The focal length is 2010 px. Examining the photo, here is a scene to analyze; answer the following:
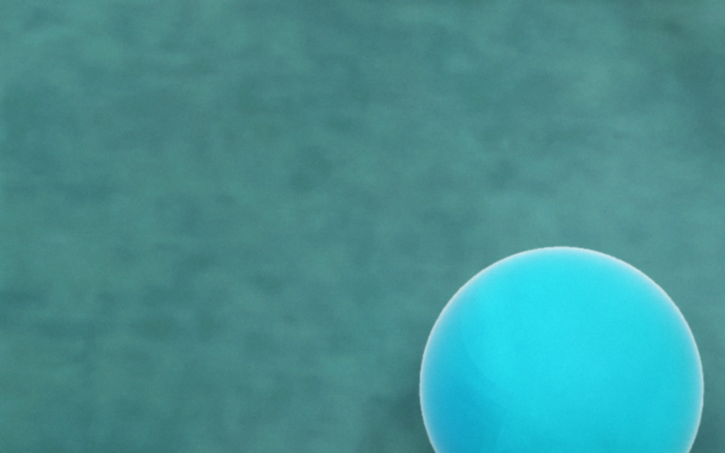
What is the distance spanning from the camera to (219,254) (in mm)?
532

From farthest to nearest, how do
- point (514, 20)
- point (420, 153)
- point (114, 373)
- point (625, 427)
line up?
point (514, 20) → point (420, 153) → point (114, 373) → point (625, 427)

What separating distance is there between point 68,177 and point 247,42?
73 millimetres

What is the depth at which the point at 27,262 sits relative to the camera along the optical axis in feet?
1.740

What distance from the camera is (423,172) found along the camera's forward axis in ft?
1.812

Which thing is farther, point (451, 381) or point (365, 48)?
point (365, 48)

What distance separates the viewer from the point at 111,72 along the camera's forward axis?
1.907 feet

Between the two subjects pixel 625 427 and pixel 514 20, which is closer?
pixel 625 427

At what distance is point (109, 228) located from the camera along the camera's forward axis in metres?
0.539

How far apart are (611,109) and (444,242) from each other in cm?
7.0

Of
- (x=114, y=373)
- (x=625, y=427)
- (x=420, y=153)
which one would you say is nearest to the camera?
(x=625, y=427)

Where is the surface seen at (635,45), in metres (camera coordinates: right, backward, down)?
(0.080, -0.588, -0.053)

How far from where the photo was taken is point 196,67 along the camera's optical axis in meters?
0.582

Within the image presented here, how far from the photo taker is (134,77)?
1.901 ft

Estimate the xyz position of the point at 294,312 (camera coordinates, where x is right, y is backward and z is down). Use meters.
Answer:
(-0.018, -0.518, 0.022)

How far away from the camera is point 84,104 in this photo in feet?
1.877

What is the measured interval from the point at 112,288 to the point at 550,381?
14.4 cm

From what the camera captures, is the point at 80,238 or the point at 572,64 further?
the point at 572,64

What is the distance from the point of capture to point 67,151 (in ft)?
1.834

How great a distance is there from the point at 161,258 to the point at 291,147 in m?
0.053

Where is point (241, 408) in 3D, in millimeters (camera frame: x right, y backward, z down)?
(-30, -496, 45)

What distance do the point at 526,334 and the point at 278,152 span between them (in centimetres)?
14.6

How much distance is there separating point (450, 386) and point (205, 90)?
0.549ft
